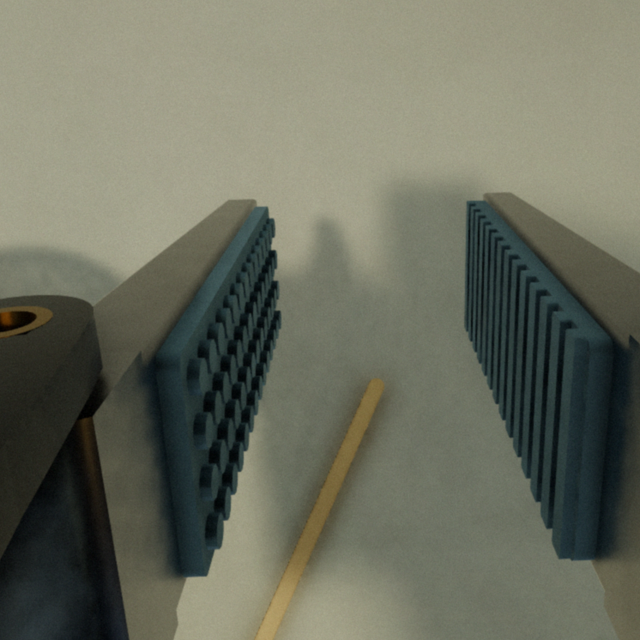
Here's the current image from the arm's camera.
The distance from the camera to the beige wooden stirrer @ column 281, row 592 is 20.0 centimeters.
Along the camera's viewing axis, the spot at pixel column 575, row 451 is 5.9 centimeters out.
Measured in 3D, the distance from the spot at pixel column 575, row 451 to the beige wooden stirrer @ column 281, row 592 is 15.8 centimeters.
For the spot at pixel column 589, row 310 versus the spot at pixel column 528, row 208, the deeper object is the spot at pixel column 528, row 208.
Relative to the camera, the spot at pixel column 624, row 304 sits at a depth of 5.9 centimeters.
